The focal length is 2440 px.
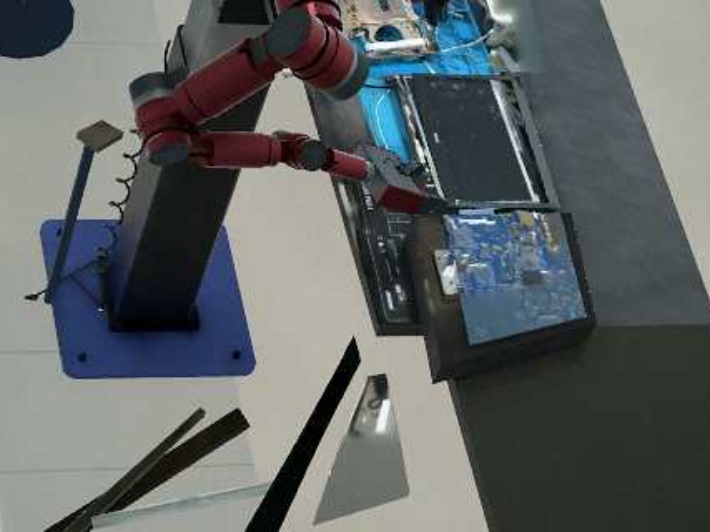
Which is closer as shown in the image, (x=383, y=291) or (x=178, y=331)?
(x=383, y=291)

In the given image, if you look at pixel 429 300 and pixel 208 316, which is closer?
pixel 429 300

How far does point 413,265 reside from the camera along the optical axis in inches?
176.45

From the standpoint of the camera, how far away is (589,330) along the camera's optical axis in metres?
4.47

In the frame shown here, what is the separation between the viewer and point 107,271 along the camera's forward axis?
5.27 m

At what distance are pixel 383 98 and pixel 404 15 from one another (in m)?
0.23

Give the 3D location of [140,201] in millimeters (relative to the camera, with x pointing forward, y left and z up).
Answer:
(4993, 439, 131)

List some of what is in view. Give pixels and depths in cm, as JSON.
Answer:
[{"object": "black screen bezel", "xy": [433, 133], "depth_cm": 471.9}, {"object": "blue motherboard", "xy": [517, 250], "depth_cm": 450.6}, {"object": "black laptop screen", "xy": [484, 155], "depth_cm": 472.3}, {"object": "dark box", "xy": [453, 338], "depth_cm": 434.3}]

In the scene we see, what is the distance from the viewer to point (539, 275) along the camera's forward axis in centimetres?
448.4

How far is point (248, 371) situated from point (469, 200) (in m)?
0.81

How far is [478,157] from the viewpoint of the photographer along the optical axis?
15.470 ft

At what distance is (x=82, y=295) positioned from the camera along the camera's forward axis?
522.3cm

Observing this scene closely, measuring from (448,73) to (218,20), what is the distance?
0.62m

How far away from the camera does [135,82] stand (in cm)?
422.3

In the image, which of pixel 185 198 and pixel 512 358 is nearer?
pixel 512 358

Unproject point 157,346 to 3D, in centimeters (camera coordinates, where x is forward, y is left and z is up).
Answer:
(518.9, 42.1, -17.2)

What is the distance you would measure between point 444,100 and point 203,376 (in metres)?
0.85

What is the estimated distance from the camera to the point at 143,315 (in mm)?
5185
